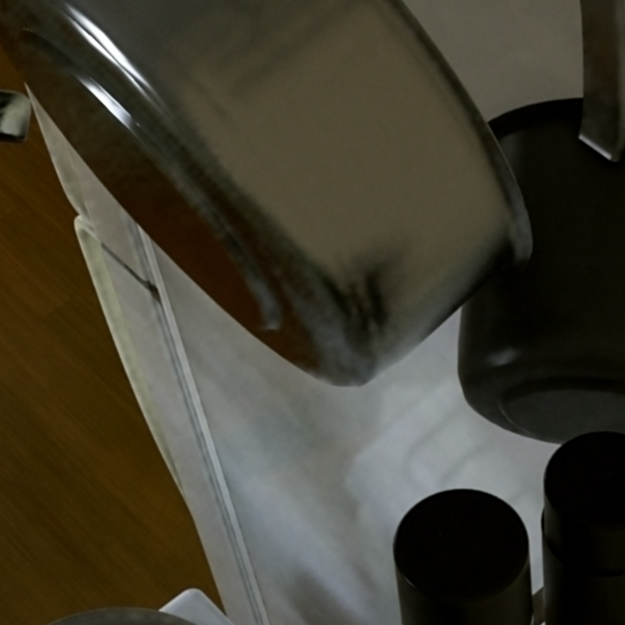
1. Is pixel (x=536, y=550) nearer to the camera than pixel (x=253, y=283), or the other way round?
pixel (x=253, y=283)
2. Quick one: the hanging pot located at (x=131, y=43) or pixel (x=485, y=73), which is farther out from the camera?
pixel (x=485, y=73)
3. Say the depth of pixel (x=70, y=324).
approximately 313.4 centimetres
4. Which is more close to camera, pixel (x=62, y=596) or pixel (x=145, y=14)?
pixel (x=145, y=14)
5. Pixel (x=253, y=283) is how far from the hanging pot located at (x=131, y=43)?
approximately 10.9 centimetres
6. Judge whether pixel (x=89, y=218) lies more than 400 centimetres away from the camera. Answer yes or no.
no
